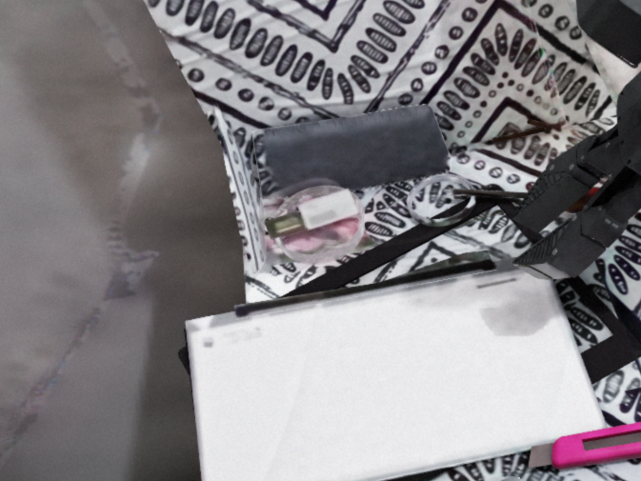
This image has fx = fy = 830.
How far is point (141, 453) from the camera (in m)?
1.32
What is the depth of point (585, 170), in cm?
62.6
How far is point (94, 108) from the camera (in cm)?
80.6
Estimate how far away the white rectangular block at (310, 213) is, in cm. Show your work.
True size ≈ 8.5 cm
Opposite edges: (266, 228), (354, 200)
Size in the image = √((354 − 266)² + (228 − 200)²) = 92 px
Depth = focal length × true size ÷ size in the image = 830 × 8.5 ÷ 92 = 76.7 cm
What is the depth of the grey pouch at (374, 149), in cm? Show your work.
True size ≈ 17.8 cm
Opposite edges: (257, 168), (443, 138)
Size in the image = √((443 − 257)² + (168 − 138)²) = 188 px
Depth = focal length × true size ÷ size in the image = 830 × 17.8 ÷ 188 = 78.6 cm
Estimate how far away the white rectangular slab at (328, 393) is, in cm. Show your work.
True size ≈ 31.5 cm
Opposite edges: (196, 432), (569, 323)
Size in the image = √((569 − 196)² + (432 − 323)²) = 389 px
Depth = focal length × true size ÷ size in the image = 830 × 31.5 ÷ 389 = 67.2 cm
